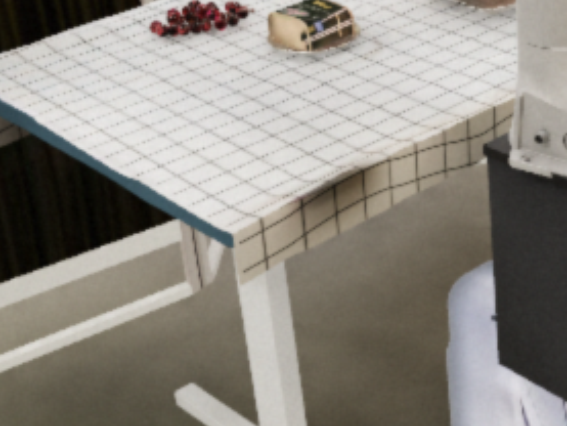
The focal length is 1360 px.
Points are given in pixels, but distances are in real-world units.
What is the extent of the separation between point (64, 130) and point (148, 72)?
0.194 meters

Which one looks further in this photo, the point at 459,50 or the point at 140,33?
the point at 140,33

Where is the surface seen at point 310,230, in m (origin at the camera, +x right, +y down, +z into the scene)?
(0.031, 0.020, 1.605)

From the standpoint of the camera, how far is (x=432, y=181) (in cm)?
171.2

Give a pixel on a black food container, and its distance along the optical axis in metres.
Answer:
[306,35], 1.941 metres

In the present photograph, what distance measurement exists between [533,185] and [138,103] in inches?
22.74

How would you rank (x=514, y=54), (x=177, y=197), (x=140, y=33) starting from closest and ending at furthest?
(x=177, y=197), (x=514, y=54), (x=140, y=33)

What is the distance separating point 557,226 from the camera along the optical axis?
62.49 inches

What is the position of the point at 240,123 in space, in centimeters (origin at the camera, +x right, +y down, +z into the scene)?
(-5.6, -11.6, 177.6)

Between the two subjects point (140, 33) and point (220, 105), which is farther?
point (140, 33)

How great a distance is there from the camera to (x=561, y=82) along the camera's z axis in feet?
4.974

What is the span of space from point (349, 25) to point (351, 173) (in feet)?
1.397

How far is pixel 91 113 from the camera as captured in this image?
73.24 inches

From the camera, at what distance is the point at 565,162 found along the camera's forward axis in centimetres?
154.5

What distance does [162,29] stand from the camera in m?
2.067

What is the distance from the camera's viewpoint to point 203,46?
6.679 ft

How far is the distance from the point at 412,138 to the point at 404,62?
242 mm

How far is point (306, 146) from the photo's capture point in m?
1.696
